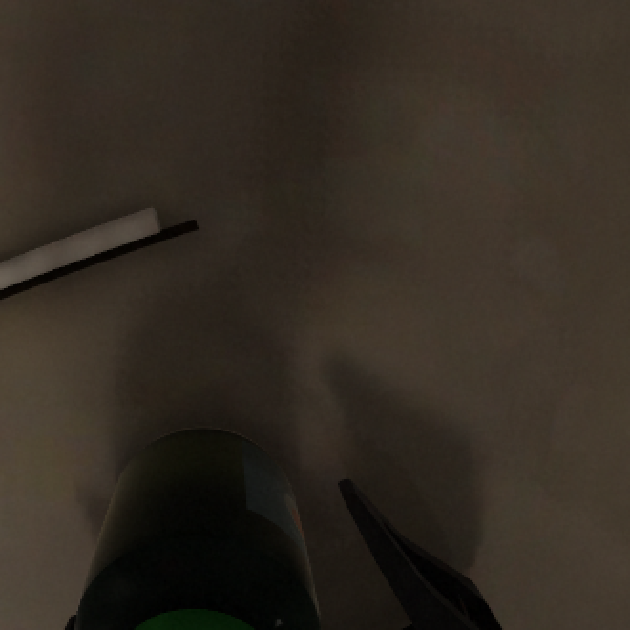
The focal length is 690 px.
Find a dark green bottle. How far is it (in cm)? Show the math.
Pixel: (174, 503)
Edges: (92, 560), (310, 570)
Apparent size = √((310 − 92)² + (570 − 560)²) = 218 px
Physical size ≈ 5.3 cm
Distance from the camera = focal length × physical size / apparent size = 690 × 5.3 / 218 = 16.8 cm
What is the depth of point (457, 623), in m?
0.166
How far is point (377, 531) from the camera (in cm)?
17.3
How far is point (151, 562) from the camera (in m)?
0.147
